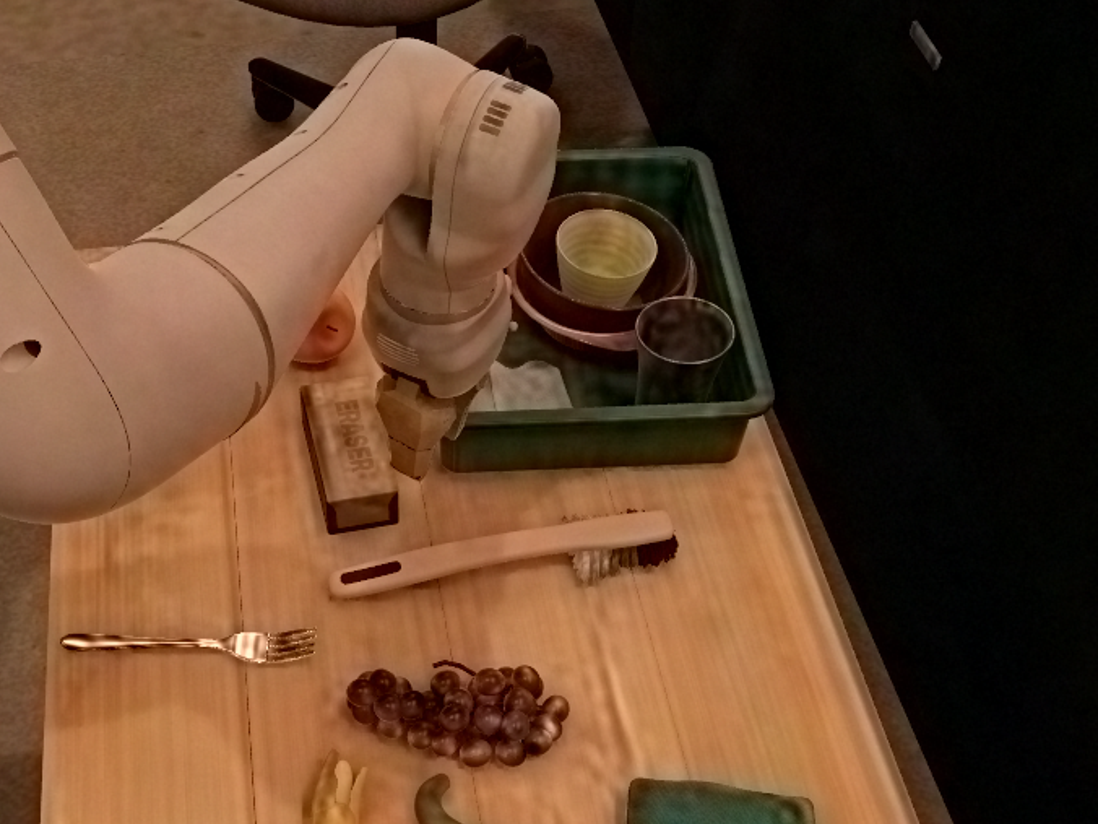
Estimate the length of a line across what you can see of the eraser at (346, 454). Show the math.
Actual size ≈ 6.0 cm
Edge pixels: (312, 463), (386, 446)
Size in pixels = √((386 − 312)² + (463 − 446)²) = 76 px
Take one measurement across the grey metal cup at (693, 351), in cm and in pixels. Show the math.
Actual size ≈ 6.9 cm
Edge pixels: (638, 351), (728, 351)
Size in pixels = 728 − 638 = 90 px
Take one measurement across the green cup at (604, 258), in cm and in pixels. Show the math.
Actual size ≈ 8.4 cm
Edge pixels: (557, 258), (654, 258)
Size in pixels = 654 − 557 = 97 px
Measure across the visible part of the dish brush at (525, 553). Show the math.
Actual size ≈ 26.0 cm
Edge pixels: (334, 571), (675, 539)
Size in pixels = √((675 − 334)² + (571 − 539)²) = 342 px
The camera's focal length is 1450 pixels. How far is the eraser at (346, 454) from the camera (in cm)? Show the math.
Depth = focal length × actual size / size in pixels = 1450 × 6.0 / 76 = 114.5 cm
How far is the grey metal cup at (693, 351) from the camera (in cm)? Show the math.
Depth = focal length × actual size / size in pixels = 1450 × 6.9 / 90 = 111.2 cm
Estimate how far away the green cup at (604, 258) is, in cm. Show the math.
Depth = focal length × actual size / size in pixels = 1450 × 8.4 / 97 = 125.6 cm
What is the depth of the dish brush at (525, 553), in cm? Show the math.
Depth = focal length × actual size / size in pixels = 1450 × 26.0 / 342 = 110.2 cm
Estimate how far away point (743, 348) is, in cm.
115.5
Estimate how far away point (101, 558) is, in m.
1.13
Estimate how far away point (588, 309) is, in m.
1.19
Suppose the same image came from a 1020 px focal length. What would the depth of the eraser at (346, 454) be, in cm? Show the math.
Depth = focal length × actual size / size in pixels = 1020 × 6.0 / 76 = 80.5 cm
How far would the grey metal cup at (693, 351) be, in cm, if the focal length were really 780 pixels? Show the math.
Depth = focal length × actual size / size in pixels = 780 × 6.9 / 90 = 59.8 cm
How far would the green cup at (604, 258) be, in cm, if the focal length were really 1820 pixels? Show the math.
Depth = focal length × actual size / size in pixels = 1820 × 8.4 / 97 = 157.6 cm
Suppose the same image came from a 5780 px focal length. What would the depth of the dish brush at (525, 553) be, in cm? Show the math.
Depth = focal length × actual size / size in pixels = 5780 × 26.0 / 342 = 439.4 cm
